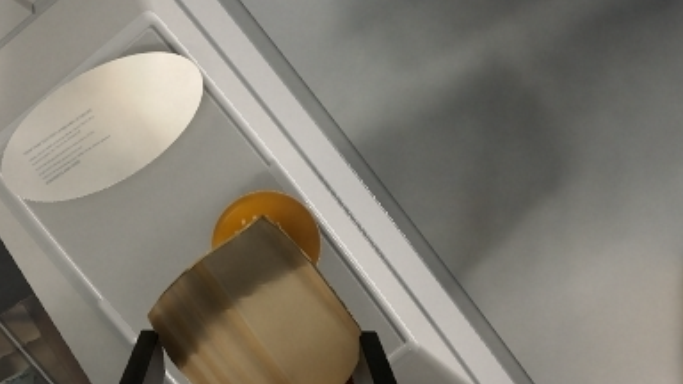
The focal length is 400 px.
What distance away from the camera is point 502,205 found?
0.295 meters

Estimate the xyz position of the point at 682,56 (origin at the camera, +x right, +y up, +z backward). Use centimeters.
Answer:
(21.1, 8.9, -31.1)

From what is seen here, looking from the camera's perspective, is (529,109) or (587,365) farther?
(587,365)

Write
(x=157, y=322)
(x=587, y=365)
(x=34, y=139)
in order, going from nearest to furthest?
1. (x=157, y=322)
2. (x=34, y=139)
3. (x=587, y=365)

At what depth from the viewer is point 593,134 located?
0.303 meters

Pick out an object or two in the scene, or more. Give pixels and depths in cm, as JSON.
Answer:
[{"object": "white oval tag", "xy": [136, 91], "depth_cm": 22.6}, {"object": "toy food slice", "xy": [253, 356], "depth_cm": 13.8}]

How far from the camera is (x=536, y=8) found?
0.938ft

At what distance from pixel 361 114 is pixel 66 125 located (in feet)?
0.626

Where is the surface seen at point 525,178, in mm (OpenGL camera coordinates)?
(115, 9, -296)

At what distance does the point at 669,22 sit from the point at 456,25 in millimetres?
138

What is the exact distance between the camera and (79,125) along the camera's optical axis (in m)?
0.220

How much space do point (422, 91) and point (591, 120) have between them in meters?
0.113

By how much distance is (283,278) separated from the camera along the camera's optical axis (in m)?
0.138

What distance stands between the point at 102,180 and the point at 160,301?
141mm

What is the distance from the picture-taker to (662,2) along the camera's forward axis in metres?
0.304

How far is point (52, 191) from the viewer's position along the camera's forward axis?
0.720ft

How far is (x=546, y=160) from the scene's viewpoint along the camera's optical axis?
0.298 m

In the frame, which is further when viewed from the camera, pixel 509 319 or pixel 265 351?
pixel 509 319
